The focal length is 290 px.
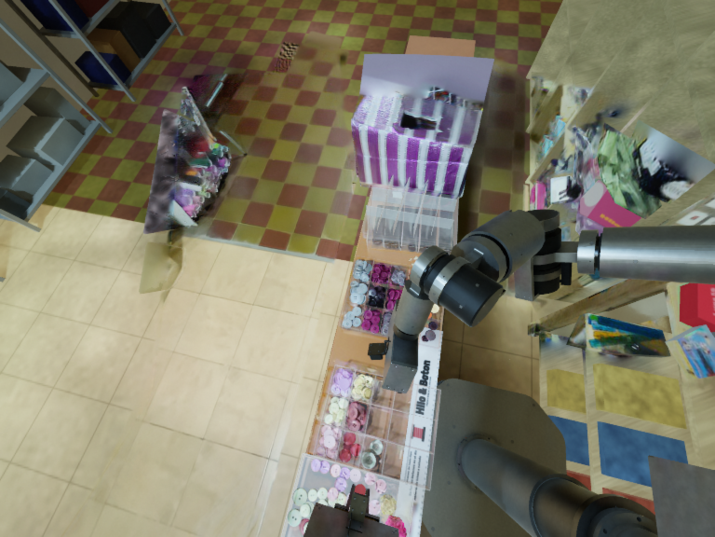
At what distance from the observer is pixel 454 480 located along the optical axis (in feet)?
3.68

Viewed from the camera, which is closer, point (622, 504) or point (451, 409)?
point (622, 504)

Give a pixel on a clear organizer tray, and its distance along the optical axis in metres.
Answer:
[408,449], 0.614 metres

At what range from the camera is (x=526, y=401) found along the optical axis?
1215 millimetres

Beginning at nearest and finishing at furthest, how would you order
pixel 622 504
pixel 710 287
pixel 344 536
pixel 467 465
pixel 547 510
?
pixel 344 536, pixel 622 504, pixel 547 510, pixel 710 287, pixel 467 465

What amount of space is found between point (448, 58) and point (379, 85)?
0.715ft

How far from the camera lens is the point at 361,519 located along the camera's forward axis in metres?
0.48

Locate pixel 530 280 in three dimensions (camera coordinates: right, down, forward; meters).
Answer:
(0.307, 0.021, 0.518)

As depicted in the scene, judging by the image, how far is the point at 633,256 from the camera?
1.394ft

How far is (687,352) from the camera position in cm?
77.3

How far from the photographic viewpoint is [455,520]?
1074 millimetres

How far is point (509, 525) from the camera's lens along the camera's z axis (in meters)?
1.06

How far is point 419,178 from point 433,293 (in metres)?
0.49

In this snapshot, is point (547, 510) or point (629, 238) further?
point (547, 510)

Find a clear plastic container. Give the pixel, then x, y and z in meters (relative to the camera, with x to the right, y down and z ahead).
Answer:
[407, 501], at (0.099, 0.464, 0.580)

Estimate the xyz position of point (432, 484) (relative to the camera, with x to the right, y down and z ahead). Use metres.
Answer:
(0.289, 0.830, 1.121)

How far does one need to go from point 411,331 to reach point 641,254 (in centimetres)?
34.7

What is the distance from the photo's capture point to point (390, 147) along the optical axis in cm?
73.5

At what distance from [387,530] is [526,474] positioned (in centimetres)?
44.5
